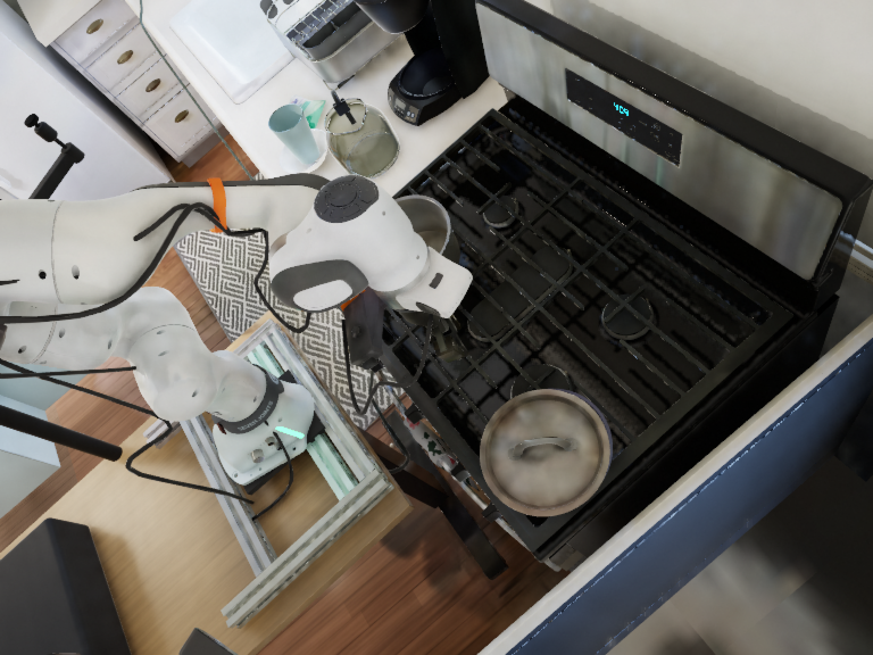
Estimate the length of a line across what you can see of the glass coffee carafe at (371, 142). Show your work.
Physical size ≈ 17.6 cm
Opposite edges: (324, 126), (399, 152)
Size in pixels = √((399 - 324)² + (152 - 126)²) = 79 px
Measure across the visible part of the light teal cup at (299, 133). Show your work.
Physical size ≈ 14.0 cm
Opposite edges: (276, 109), (319, 154)
Size in pixels = √((319 - 276)² + (154 - 109)²) = 62 px
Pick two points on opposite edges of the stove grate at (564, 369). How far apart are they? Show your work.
Physical size ≈ 53.0 cm
Opposite edges: (461, 463), (698, 249)
Size in pixels = √((698 - 461)² + (463 - 249)²) = 319 px
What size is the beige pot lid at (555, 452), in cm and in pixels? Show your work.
Physical size ≈ 19.2 cm
Opposite edges: (479, 452), (610, 452)
Size in pixels = 610 - 479 = 131 px
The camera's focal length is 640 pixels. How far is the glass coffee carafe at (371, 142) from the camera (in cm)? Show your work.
Distance = focal length × physical size / size in pixels = 640 × 17.6 / 79 = 142.6 cm
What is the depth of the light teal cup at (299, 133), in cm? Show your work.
Distance = focal length × physical size / size in pixels = 640 × 14.0 / 62 = 144.5 cm
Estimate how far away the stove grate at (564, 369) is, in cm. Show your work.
Distance = focal length × physical size / size in pixels = 640 × 53.0 / 319 = 106.3 cm
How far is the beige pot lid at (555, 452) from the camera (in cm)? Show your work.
Distance = focal length × physical size / size in pixels = 640 × 19.2 / 131 = 93.8 cm
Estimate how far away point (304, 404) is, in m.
1.247
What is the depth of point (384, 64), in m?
1.636
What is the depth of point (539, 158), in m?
1.337
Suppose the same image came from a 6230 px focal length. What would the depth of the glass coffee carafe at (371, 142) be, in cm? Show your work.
Distance = focal length × physical size / size in pixels = 6230 × 17.6 / 79 = 1387.9 cm
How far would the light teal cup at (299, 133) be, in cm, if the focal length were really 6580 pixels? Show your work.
Distance = focal length × physical size / size in pixels = 6580 × 14.0 / 62 = 1485.8 cm
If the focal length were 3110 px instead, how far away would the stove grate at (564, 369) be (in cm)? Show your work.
Distance = focal length × physical size / size in pixels = 3110 × 53.0 / 319 = 516.7 cm
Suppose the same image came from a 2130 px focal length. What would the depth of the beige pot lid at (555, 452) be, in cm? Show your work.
Distance = focal length × physical size / size in pixels = 2130 × 19.2 / 131 = 312.2 cm
